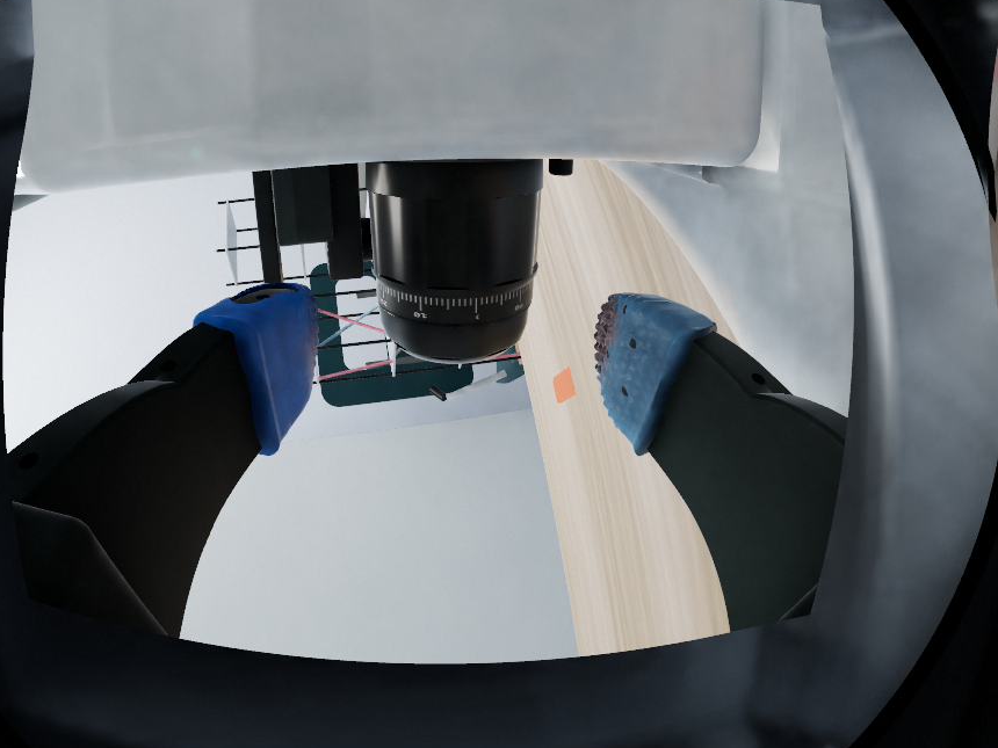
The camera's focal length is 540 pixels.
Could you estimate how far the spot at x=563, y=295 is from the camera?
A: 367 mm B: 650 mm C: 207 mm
A
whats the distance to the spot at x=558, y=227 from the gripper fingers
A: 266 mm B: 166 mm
A
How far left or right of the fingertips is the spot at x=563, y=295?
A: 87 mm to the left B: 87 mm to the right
B
